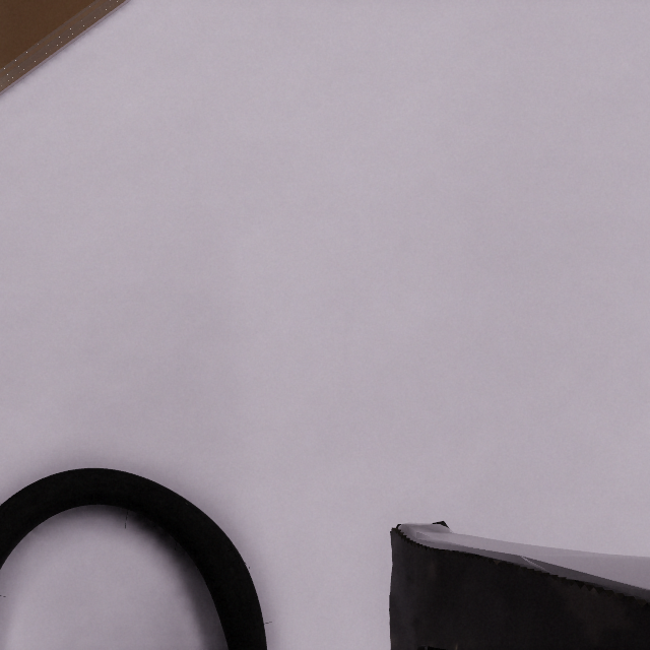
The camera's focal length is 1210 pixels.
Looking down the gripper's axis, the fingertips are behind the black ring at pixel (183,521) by 4.6cm.
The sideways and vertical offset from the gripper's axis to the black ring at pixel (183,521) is 1.2cm to the right and 1.3cm down.
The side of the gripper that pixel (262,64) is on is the right.
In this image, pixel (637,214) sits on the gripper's right.
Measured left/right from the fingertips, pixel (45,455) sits 0.8cm to the left.
